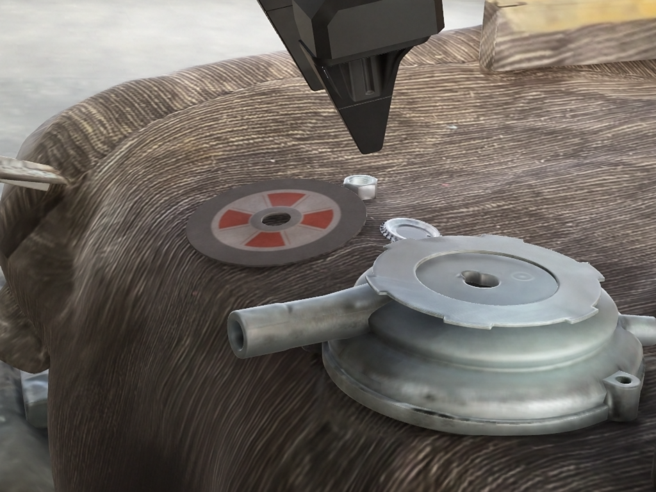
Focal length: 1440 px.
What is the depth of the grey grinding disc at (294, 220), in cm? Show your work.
Physical span ~ 9.8 cm
Edge pixels: (185, 234), (366, 211)
Span in the image = sqrt((366 - 185)**2 + (234 - 211)**2) = 182 px
Distance from the camera = focal length * physical span / span in the image = 1440 * 9.8 / 182 = 77.5 cm
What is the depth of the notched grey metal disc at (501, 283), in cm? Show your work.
Physical span ~ 9.9 cm
Edge pixels: (372, 267), (600, 296)
Span in the image = sqrt((600 - 372)**2 + (296 - 267)**2) = 230 px
Distance from the camera = focal length * physical span / span in the image = 1440 * 9.9 / 230 = 62.0 cm
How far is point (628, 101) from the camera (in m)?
1.001
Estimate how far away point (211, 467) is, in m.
0.697
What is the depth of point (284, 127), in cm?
89.3
